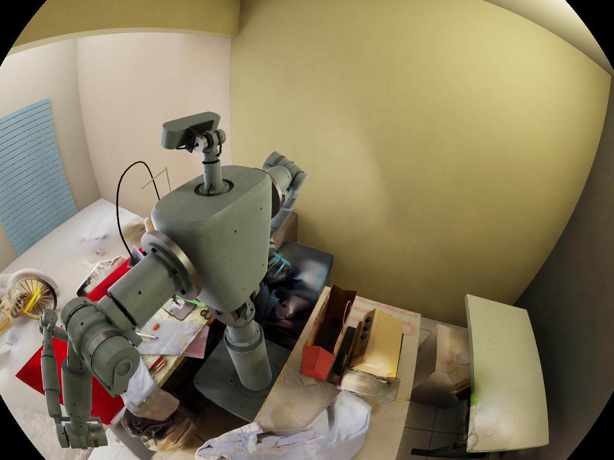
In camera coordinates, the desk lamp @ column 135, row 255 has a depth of 78.6 centimetres.
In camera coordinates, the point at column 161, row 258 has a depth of 37.9 centimetres.
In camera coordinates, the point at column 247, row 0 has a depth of 107.4 centimetres.
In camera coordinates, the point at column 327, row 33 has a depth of 109.3 centimetres.
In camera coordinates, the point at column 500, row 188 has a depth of 116.7 centimetres.
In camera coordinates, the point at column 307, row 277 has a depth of 135.5 centimetres.
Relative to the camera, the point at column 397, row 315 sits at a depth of 109.5 centimetres.
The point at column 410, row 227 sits 157.5 centimetres from the camera.
